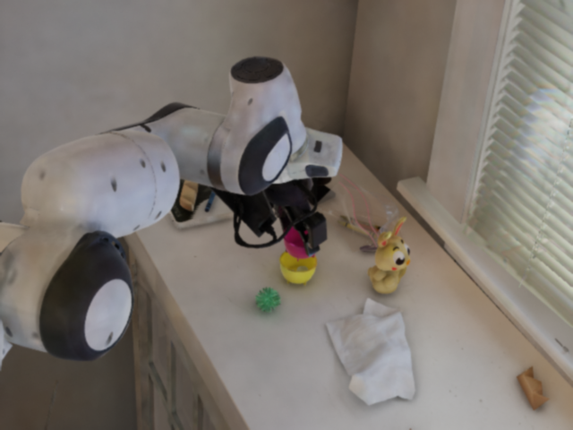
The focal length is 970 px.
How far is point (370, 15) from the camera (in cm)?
169.0
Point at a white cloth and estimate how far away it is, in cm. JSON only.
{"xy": [378, 347], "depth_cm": 139.5}
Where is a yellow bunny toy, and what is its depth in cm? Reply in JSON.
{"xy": [389, 248], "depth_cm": 146.4}
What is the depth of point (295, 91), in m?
1.27
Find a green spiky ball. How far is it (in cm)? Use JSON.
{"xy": [268, 296], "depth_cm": 145.7}
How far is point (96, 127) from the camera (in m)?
1.62
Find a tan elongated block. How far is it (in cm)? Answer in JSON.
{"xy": [192, 188], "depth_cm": 166.9}
